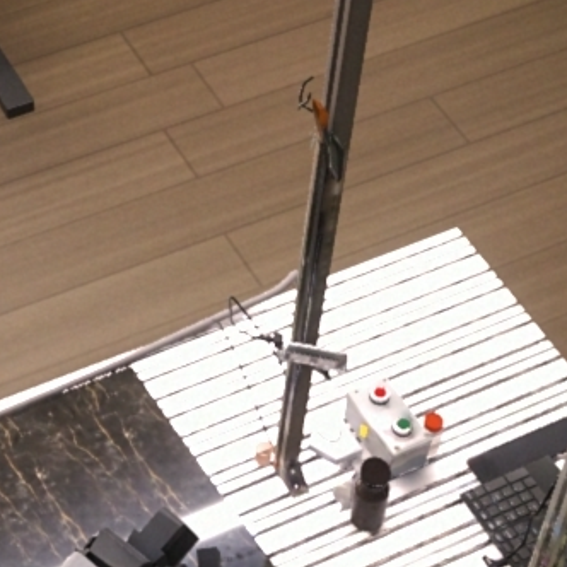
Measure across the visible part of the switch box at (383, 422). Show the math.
Physical size ~ 15.0 cm
Edges: (357, 386), (416, 467)
Size in the image = sqrt((416 - 357)**2 + (467 - 386)**2) = 100 px
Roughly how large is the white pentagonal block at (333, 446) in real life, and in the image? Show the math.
Physical size ~ 8.0 cm
Edges: (316, 420), (344, 462)
Size in the image = sqrt((344 - 316)**2 + (462 - 420)**2) = 50 px
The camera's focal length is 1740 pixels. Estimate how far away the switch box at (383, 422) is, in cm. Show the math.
Distance = focal length * physical size / size in the image = 1740 * 15.0 / 100 = 261.0 cm
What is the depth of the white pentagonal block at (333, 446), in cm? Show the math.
Distance = focal length * physical size / size in the image = 1740 * 8.0 / 50 = 278.4 cm
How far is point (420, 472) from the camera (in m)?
2.580
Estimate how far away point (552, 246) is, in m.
3.877
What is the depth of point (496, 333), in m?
2.749
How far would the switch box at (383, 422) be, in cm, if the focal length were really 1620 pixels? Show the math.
Distance = focal length * physical size / size in the image = 1620 * 15.0 / 100 = 243.0 cm
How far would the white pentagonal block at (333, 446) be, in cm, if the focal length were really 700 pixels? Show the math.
Distance = focal length * physical size / size in the image = 700 * 8.0 / 50 = 112.0 cm
